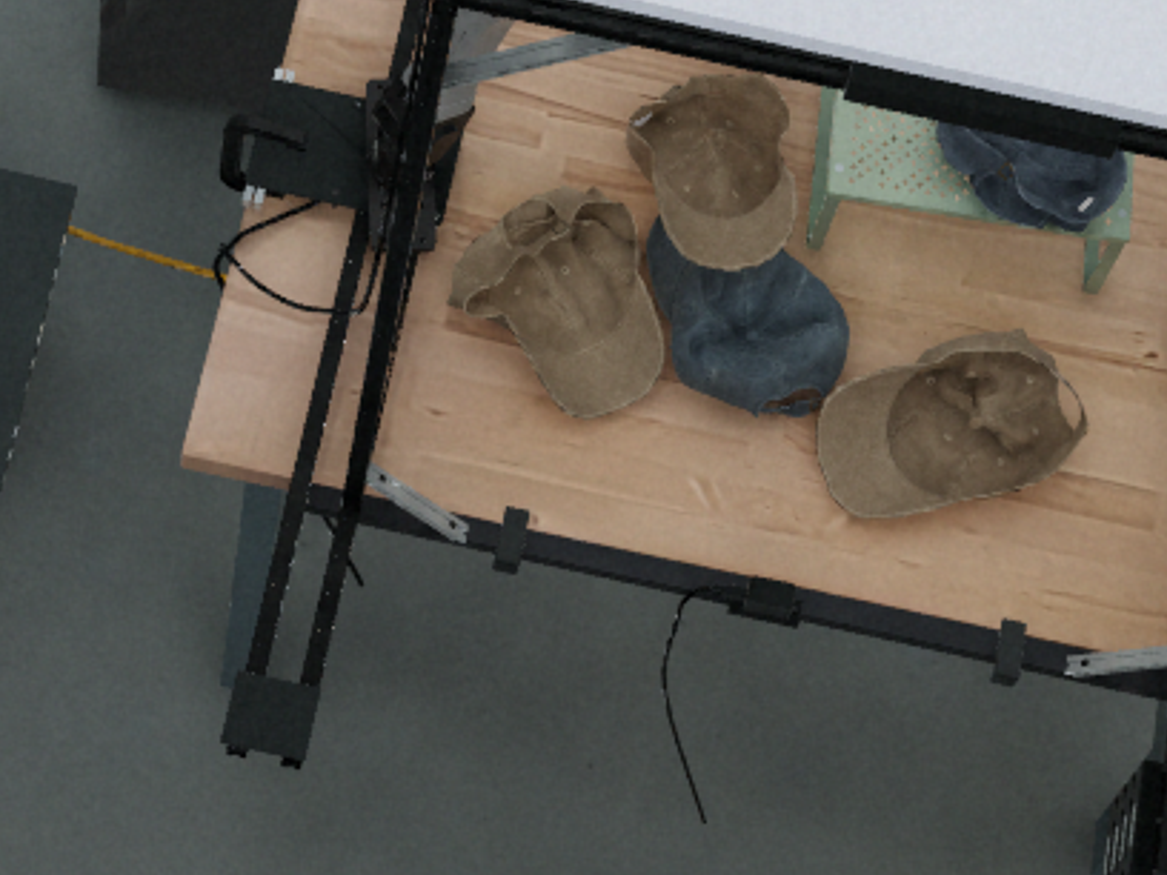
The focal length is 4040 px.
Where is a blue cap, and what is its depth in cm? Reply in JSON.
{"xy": [716, 324], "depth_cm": 420.3}
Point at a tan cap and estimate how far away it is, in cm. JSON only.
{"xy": [1013, 436], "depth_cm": 421.8}
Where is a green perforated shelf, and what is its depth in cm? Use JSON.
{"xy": [971, 207], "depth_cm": 421.0}
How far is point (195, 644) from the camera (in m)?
4.911
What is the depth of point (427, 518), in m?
4.082
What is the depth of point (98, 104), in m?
5.256
